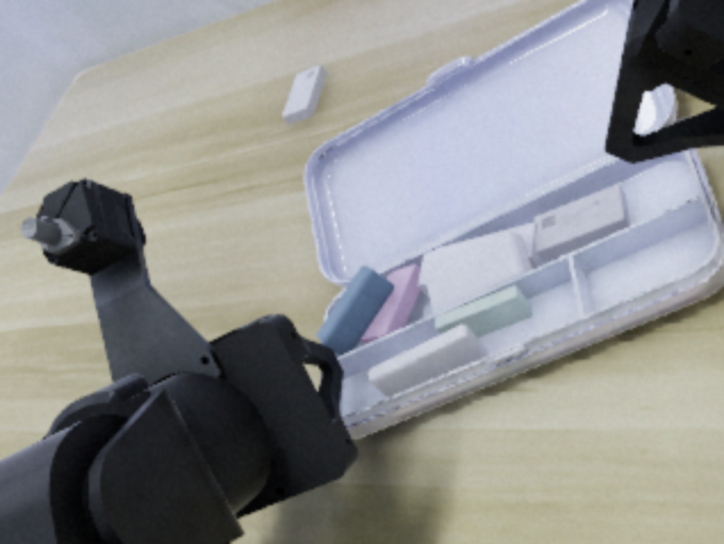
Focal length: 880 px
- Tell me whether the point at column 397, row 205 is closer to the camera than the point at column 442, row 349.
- nope
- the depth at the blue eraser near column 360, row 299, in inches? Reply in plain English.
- From the lens, the blue eraser near column 360, row 299 is about 17.2 inches away.
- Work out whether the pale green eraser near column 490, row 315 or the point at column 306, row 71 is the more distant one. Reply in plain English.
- Of the pale green eraser near column 490, row 315 and the point at column 306, row 71, the camera is farther from the point at column 306, row 71.
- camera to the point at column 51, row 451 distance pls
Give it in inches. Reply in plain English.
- The point at column 51, row 451 appears at a camera distance of 9.8 inches.
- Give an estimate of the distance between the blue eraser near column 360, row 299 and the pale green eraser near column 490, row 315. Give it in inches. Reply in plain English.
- The blue eraser near column 360, row 299 and the pale green eraser near column 490, row 315 sit about 2.8 inches from each other.
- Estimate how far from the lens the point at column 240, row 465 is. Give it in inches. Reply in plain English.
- The z-distance from the camera to the point at column 240, row 465 is 12.3 inches.
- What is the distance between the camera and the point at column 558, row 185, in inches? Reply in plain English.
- The range from the camera to the point at column 558, row 185 is 16.7 inches.
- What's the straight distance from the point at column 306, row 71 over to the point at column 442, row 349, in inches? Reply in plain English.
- Taking depth into account, the point at column 306, row 71 and the point at column 442, row 349 are 13.2 inches apart.
